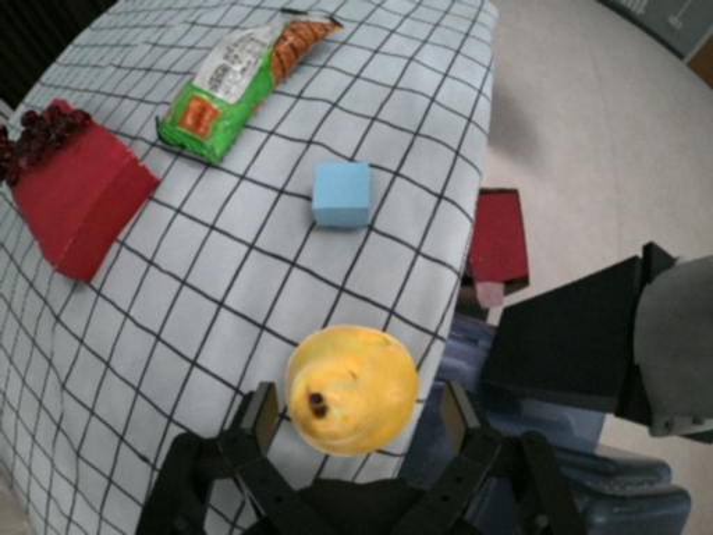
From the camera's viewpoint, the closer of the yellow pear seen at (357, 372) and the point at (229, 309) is the yellow pear seen at (357, 372).
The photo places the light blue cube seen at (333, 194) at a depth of 199 mm.
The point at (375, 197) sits 229 mm from the camera.
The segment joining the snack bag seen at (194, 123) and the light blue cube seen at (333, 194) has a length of 142 mm.
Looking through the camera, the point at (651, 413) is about 177 mm away.
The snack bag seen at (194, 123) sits 223 mm from the camera.
